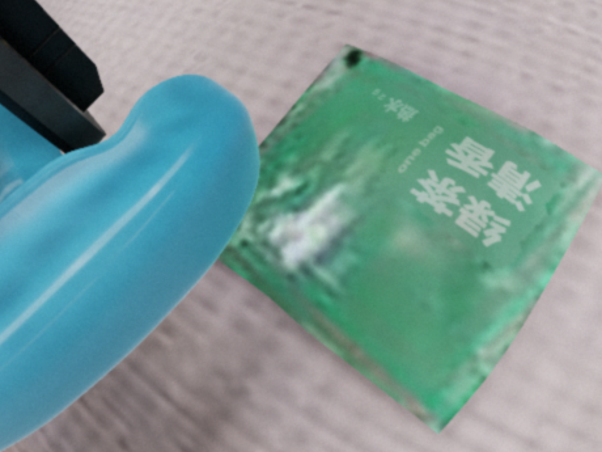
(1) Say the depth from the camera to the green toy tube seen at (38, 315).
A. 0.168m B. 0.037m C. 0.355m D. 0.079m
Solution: B
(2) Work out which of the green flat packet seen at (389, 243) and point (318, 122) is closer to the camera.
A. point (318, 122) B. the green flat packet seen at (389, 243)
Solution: B
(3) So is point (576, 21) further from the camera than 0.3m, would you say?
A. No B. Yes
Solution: A
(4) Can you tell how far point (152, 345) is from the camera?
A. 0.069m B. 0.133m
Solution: B
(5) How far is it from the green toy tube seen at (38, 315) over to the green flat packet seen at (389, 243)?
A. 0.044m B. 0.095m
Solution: B
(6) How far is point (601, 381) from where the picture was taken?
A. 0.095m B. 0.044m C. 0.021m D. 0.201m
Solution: A
